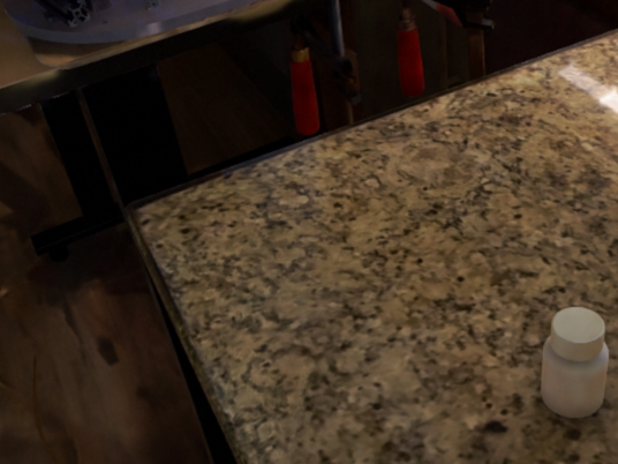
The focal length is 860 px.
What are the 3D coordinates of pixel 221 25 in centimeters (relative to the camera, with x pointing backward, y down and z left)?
(-79.2, -18.8, 7.9)

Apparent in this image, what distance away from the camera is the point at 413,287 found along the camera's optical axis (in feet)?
1.829

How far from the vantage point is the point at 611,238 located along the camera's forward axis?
22.34 inches

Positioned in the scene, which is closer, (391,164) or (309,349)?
(309,349)

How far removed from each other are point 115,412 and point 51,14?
1.003 meters

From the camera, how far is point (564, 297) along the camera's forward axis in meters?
0.532

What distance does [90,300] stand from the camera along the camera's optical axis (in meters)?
1.880

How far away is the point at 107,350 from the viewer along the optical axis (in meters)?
1.755

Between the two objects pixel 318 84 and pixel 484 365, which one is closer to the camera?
pixel 484 365

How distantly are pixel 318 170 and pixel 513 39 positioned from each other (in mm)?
600

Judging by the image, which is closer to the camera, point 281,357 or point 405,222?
point 281,357

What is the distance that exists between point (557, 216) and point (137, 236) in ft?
0.996

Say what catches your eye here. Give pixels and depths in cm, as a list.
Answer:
- small white pill bottle (585, 396): 44.9 cm

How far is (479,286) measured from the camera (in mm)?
550

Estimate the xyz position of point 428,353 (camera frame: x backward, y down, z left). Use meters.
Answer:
(-0.513, 0.073, -0.072)

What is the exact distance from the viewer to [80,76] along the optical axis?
2.485ft

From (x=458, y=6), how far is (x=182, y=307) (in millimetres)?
478

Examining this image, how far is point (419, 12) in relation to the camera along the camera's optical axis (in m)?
1.397
